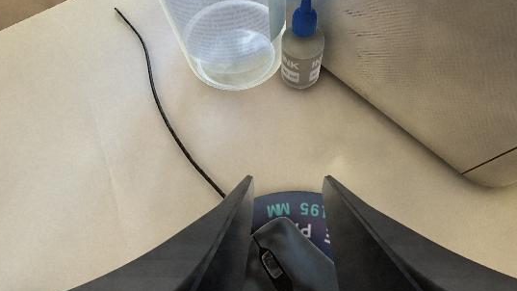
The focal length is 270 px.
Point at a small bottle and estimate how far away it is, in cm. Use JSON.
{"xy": [303, 57], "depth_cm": 21.7}
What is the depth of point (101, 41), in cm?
29.3
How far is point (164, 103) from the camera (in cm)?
25.3
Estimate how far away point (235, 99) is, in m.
0.25
